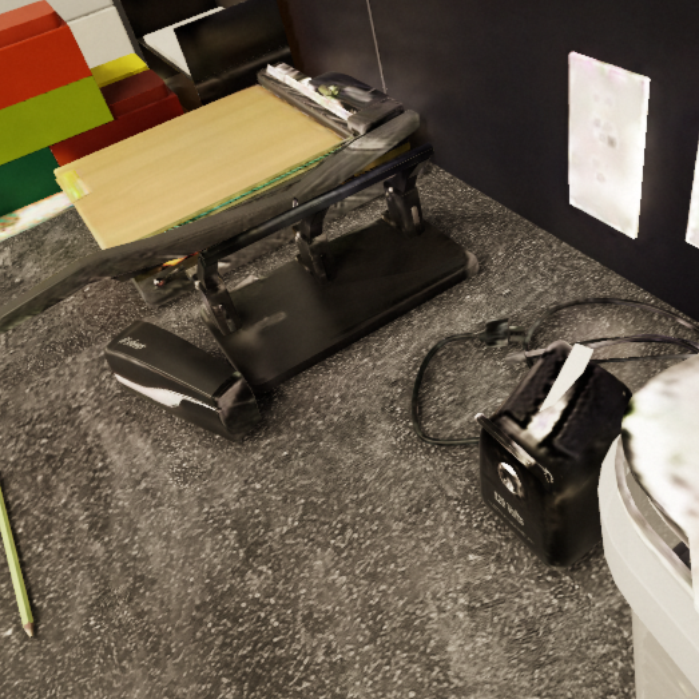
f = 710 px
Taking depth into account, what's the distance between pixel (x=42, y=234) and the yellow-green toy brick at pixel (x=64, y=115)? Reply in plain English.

The distance is about 169 mm.

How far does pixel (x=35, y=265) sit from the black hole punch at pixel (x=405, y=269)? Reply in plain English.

Somewhere around 483 mm.

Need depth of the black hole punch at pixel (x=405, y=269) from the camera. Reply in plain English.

Approximately 716 mm.

